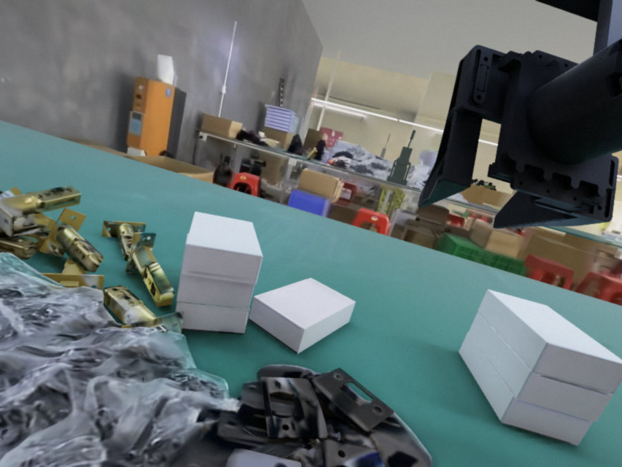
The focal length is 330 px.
**Is the plastic bag near [94, 333] nearer than 280 millimetres to the camera or not?
Options: No | Yes**
Yes

**Is point [232, 288] nearer than 100 millimetres to the camera or not?
Options: No | Yes**
No

**Is the brass latch near [117, 303] nearer than 130 millimetres to the camera or not?
Options: Yes | No**
No

**Is point [339, 428] nearer than 100 millimetres to the camera or not?
Options: Yes | No**
No

**Is point [615, 0] nearer than 130 millimetres to the camera or not?
Options: Yes | No**
No

**Is point [130, 309] nearer than 200 millimetres to the camera or not?
Options: No | Yes**
No

